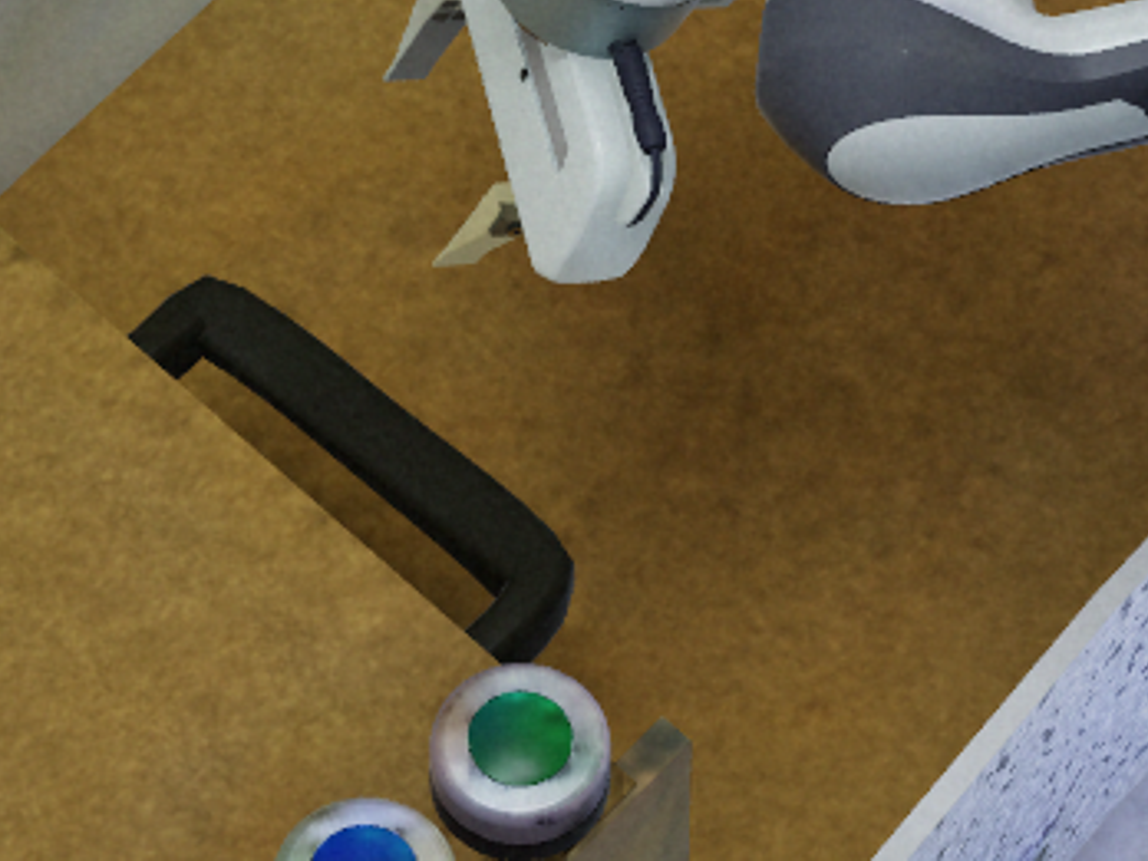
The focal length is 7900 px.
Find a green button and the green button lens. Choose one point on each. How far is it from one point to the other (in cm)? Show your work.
Green button: pixel (552, 816), depth ≈ 299.9 cm
Green button lens: pixel (532, 740), depth ≈ 300.9 cm
Gap across the image ≈ 2.9 cm
Depth gap = 300.9 − 299.9 = 1.0 cm
Total distance = √(gap across the image² + depth gap²) = √(2.9² + 1.0²) = 3.1 cm
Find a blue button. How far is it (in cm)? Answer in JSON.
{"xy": [400, 819], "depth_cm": 299.0}
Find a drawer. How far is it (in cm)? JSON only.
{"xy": [249, 354], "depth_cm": 321.1}
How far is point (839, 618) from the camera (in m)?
3.340
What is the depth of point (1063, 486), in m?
3.377
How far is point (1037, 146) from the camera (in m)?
2.871
